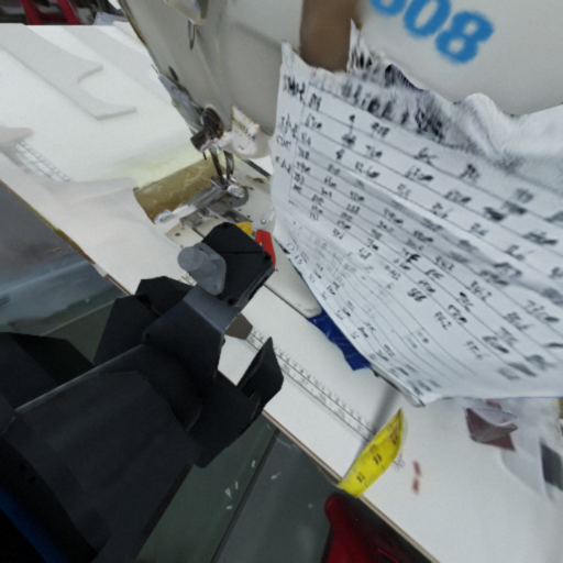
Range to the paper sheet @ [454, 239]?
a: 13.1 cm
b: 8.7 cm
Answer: b
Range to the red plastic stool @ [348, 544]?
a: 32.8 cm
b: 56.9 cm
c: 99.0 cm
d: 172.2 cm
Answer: b
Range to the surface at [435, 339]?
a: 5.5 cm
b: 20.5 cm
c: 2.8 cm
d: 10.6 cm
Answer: d
